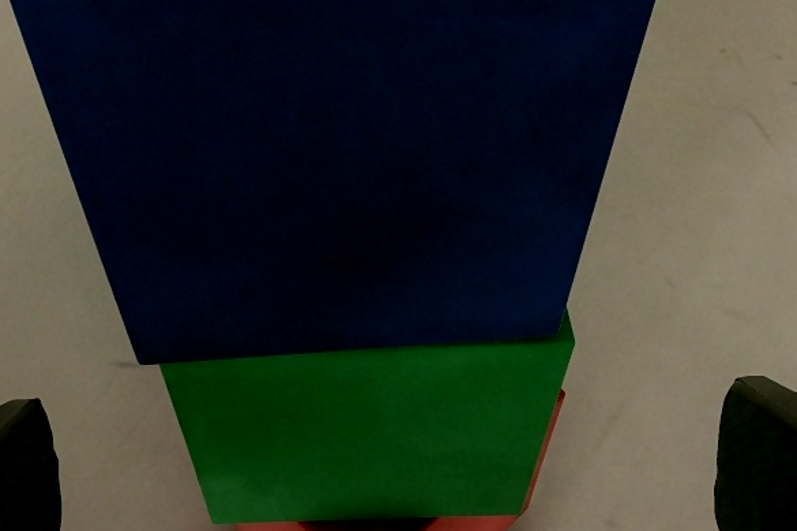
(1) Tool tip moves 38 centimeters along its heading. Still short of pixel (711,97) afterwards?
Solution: Nope
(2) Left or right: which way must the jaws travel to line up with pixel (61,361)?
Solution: Left
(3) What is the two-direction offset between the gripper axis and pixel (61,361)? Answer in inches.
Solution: 3.0 inches to the left; 1.6 inches down
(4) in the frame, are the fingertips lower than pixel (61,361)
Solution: Yep
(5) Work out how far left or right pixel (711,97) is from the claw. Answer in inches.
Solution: 4.5 inches to the right
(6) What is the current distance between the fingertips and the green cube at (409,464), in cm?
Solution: 0.9 centimeters
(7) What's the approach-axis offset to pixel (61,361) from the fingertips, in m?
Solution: 0.093 meters
